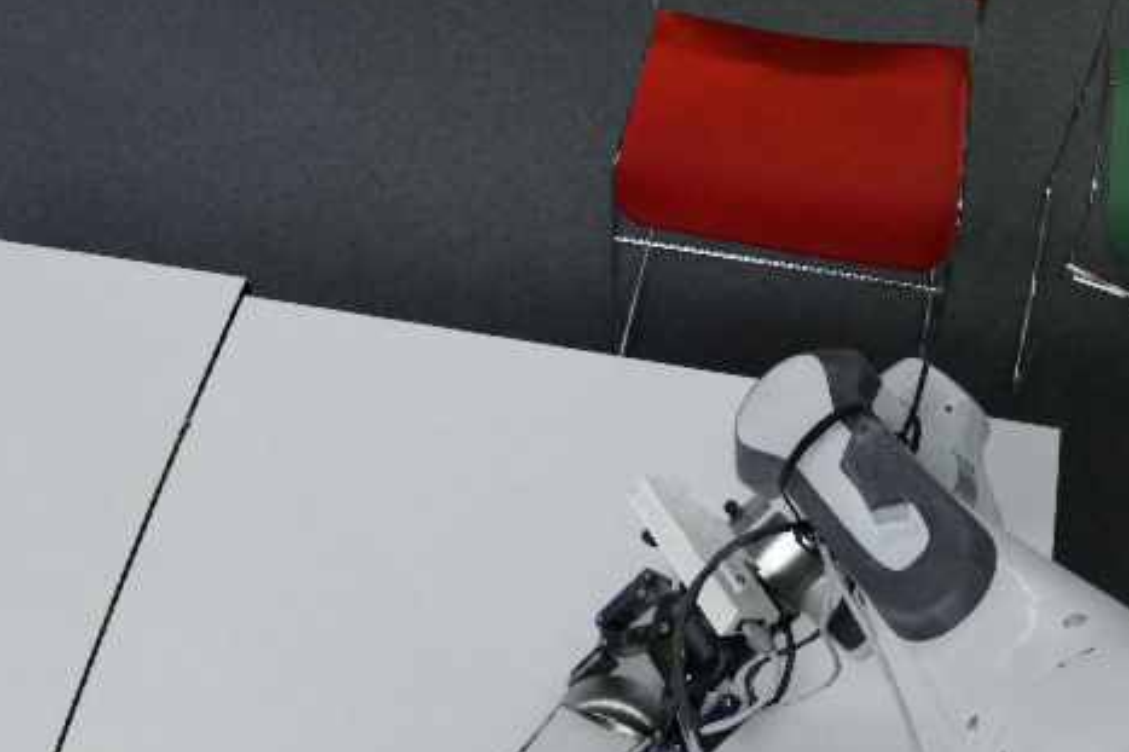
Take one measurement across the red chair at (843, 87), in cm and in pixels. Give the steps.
Real size ≈ 44.6 cm
Endpoints: (639, 70), (971, 99)
Size in the image = √((971 − 639)² + (99 − 70)²) = 333 px
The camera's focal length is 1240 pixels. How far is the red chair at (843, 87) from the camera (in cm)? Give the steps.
Depth = focal length × real size ÷ size in the image = 1240 × 44.6 ÷ 333 = 166.1 cm
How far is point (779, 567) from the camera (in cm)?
78.2
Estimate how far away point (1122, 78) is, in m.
1.532
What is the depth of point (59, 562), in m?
1.023
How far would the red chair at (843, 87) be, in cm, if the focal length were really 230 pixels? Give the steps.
Depth = focal length × real size ÷ size in the image = 230 × 44.6 ÷ 333 = 30.8 cm
